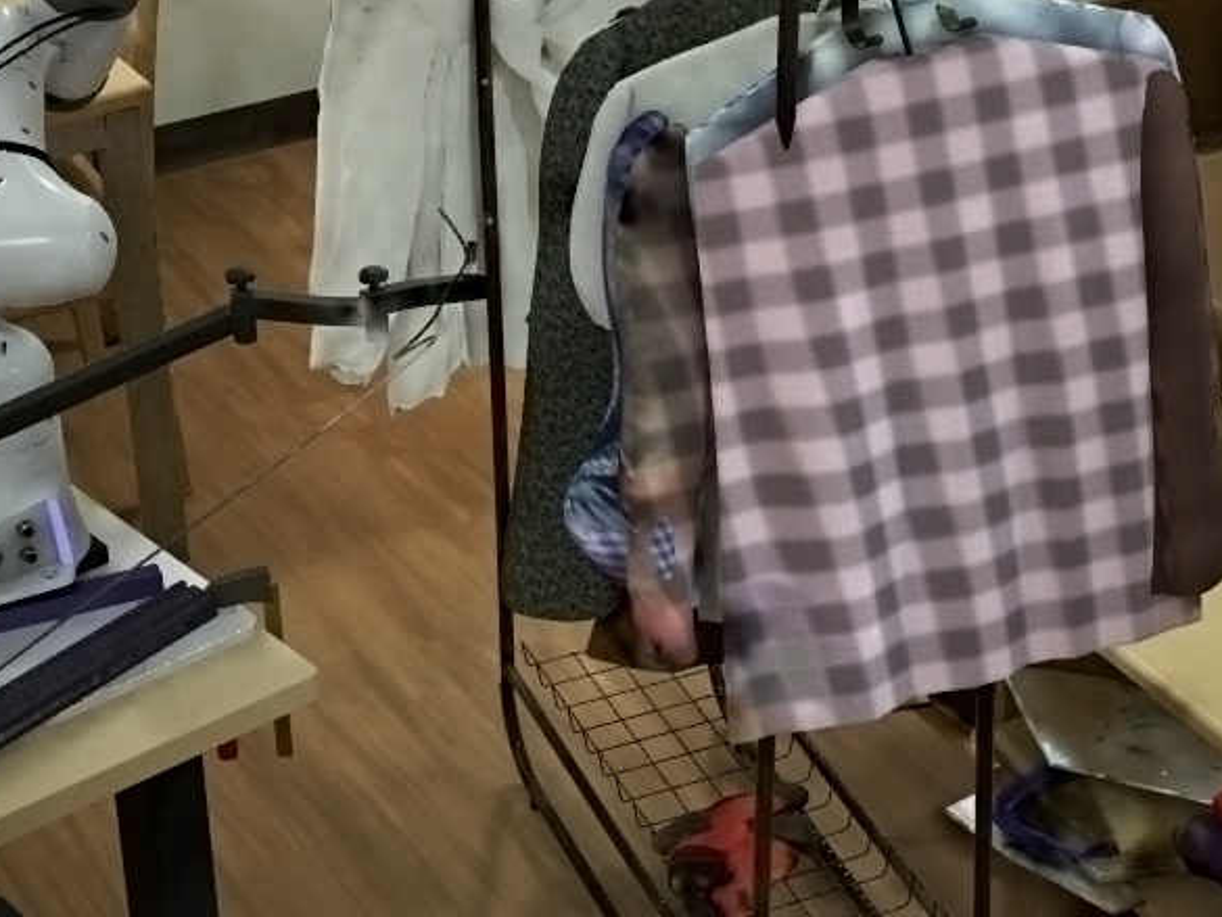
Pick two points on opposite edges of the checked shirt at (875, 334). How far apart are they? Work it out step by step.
Actual size ≈ 57.1 cm
Endpoints: (622, 363), (1211, 296)
Size in the image = √((1211 − 622)² + (363 − 296)²) = 593 px
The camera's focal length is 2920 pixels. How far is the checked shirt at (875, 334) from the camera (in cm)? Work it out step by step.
Distance from the camera = focal length × actual size ÷ size in the image = 2920 × 57.1 ÷ 593 = 281.2 cm
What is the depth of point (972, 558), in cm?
288.9
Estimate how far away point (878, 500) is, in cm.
284.7
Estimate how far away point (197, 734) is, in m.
2.759
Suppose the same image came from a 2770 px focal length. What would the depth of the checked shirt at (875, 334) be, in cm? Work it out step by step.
Distance from the camera = focal length × actual size ÷ size in the image = 2770 × 57.1 ÷ 593 = 266.7 cm
